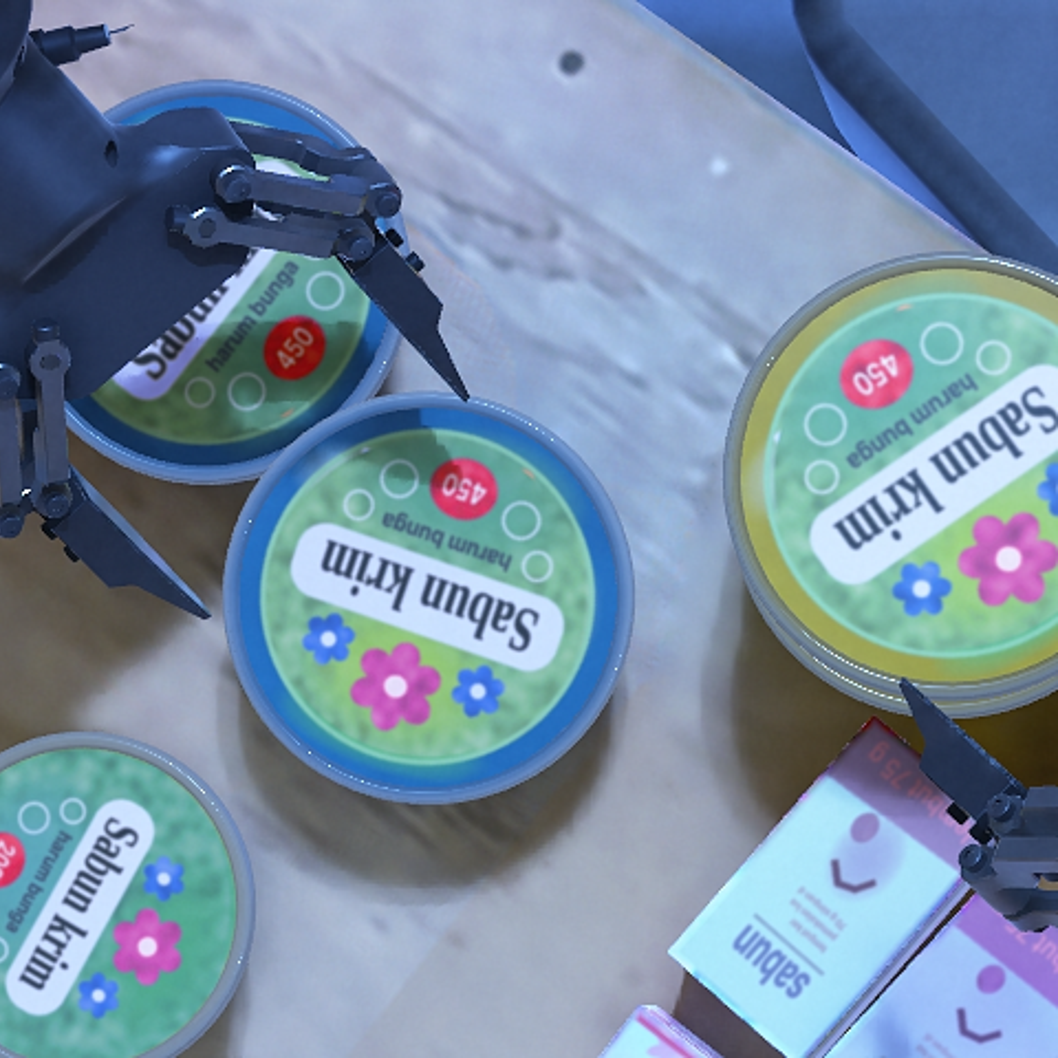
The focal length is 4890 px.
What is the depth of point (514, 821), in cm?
139.6
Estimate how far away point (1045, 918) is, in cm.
109.7
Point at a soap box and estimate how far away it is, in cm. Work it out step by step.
Location: (832, 891)
Edge pixels: (770, 833), (906, 951)
Apparent span = √((906 - 770)² + (951 - 833)²) = 180 px
Real span ≈ 4.8 cm
Depth = focal length · real span / apparent span = 4890 · 4.8 / 180 = 130.4 cm
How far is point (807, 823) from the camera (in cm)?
132.0
